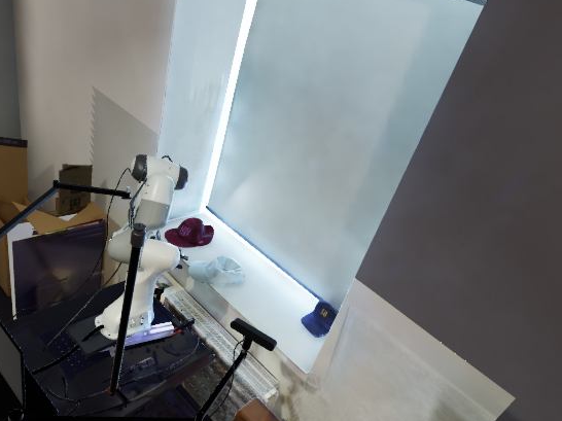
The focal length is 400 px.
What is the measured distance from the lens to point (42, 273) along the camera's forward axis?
2253 mm

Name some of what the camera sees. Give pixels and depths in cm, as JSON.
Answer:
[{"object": "dark blue cap", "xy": [325, 316], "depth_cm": 195.8}, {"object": "dark red cap", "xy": [192, 227], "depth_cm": 231.9}, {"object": "light grey cap", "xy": [233, 272], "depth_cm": 205.2}]

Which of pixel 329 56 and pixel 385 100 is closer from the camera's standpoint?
pixel 385 100

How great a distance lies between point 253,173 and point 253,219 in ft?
0.869

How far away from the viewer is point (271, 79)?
207.2 cm

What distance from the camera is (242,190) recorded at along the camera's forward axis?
2.347 metres

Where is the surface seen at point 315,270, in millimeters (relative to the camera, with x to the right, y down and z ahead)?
(183, 313, 2073)

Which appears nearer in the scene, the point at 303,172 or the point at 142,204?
the point at 142,204

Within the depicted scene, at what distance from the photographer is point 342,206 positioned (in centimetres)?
191.0

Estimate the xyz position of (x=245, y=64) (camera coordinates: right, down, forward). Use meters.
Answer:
(-0.180, -0.761, 2.166)

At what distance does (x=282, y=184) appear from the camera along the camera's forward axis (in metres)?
2.136

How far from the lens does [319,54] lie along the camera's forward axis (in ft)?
6.139

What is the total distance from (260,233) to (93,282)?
1.121 metres

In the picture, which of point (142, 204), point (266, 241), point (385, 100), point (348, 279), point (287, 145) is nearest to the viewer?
point (142, 204)

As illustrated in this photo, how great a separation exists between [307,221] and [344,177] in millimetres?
325

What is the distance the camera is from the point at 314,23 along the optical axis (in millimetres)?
1866

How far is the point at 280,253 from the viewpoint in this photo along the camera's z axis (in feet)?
7.287

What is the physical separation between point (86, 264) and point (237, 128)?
1198mm
